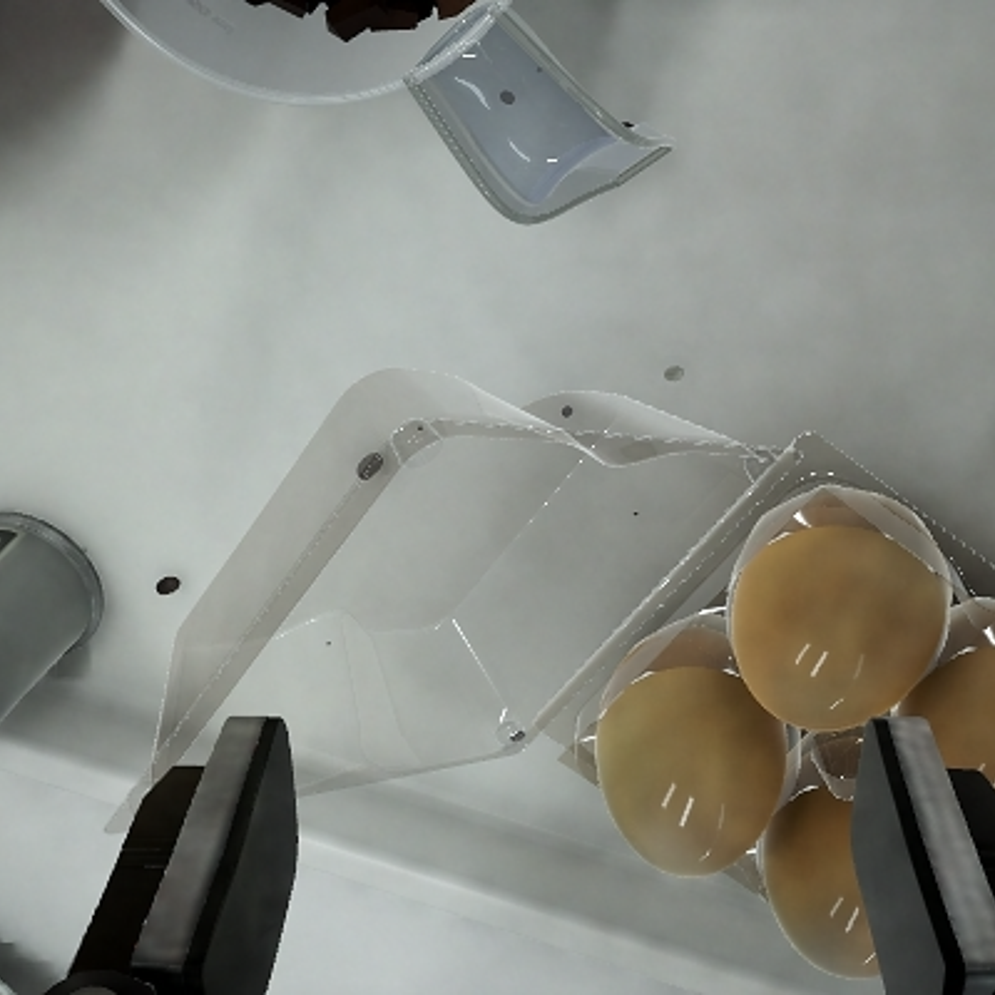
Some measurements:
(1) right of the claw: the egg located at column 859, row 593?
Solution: Yes
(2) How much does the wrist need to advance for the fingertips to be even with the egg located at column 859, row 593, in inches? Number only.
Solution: 3.9
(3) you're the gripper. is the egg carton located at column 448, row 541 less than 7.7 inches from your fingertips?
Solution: Yes
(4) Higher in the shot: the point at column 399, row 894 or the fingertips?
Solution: The fingertips
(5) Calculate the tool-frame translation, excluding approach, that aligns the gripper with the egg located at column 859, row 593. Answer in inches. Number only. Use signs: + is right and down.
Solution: 2.3, 1.7
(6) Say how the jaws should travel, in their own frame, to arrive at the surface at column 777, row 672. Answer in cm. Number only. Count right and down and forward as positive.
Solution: 4.2, 5.8, 9.2
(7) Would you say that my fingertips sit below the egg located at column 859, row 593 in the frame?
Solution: Yes
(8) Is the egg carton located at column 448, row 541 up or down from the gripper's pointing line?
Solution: down
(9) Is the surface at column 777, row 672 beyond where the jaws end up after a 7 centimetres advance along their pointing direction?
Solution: Yes
